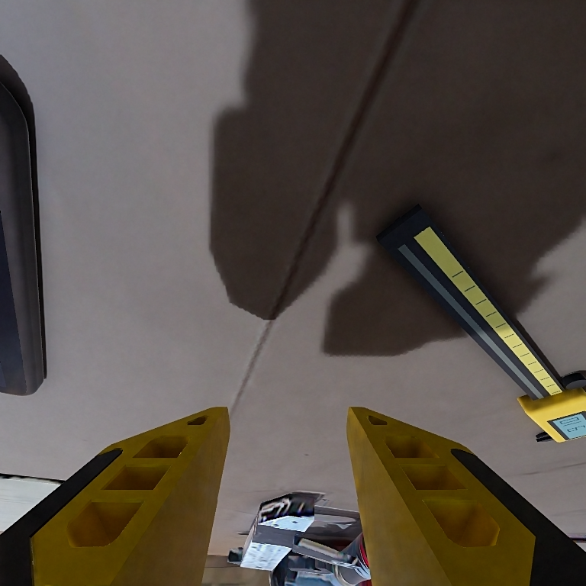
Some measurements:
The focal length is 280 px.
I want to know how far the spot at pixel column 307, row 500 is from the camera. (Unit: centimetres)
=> Roughly 31.7 centimetres.
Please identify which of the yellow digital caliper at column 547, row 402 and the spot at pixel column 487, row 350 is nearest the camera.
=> The spot at pixel column 487, row 350.
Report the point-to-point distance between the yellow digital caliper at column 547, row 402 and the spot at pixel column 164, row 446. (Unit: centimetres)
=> Roughly 19.7 centimetres.
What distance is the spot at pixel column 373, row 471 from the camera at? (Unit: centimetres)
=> Roughly 7.4 centimetres.
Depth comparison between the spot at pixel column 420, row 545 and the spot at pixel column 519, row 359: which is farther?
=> The spot at pixel column 519, row 359.
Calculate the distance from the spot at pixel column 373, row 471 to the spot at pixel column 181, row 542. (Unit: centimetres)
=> Roughly 5.0 centimetres.
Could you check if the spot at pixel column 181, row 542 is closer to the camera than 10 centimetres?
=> Yes.
